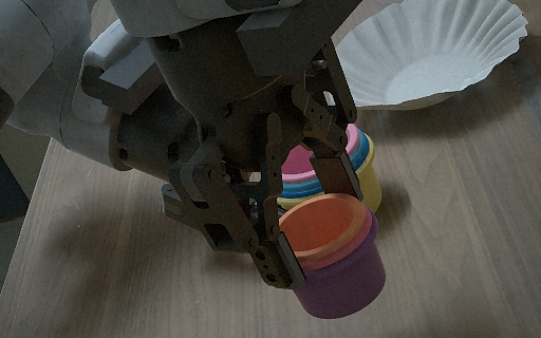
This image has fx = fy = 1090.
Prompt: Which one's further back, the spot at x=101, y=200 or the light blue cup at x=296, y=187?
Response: spot at x=101, y=200

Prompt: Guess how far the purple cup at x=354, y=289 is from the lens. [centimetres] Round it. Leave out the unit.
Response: 62

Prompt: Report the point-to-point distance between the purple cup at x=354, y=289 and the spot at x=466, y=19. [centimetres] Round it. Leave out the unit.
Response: 40

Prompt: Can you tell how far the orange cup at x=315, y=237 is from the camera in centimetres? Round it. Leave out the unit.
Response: 66

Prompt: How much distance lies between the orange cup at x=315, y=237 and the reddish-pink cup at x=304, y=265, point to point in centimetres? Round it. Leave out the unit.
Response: 5

